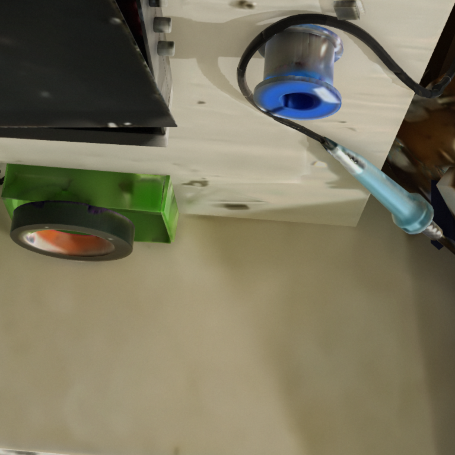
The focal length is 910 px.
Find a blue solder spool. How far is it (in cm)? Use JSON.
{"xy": [298, 55], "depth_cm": 50.9}
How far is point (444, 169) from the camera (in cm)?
73.2
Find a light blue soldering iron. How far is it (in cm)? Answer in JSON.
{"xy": [401, 203], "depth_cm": 68.9}
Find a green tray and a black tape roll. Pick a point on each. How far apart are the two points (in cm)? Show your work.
Green tray: pixel (120, 191), depth ≈ 75.1 cm
Black tape roll: pixel (41, 217), depth ≈ 74.4 cm
Offset in the image plane ≈ 6.7 cm
Depth offset = 75.1 - 74.4 = 0.7 cm
Distance = √(offset in the image plane² + depth offset²) = √(6.7² + 0.7²) = 6.7 cm
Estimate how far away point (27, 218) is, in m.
0.752
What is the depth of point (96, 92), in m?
0.511
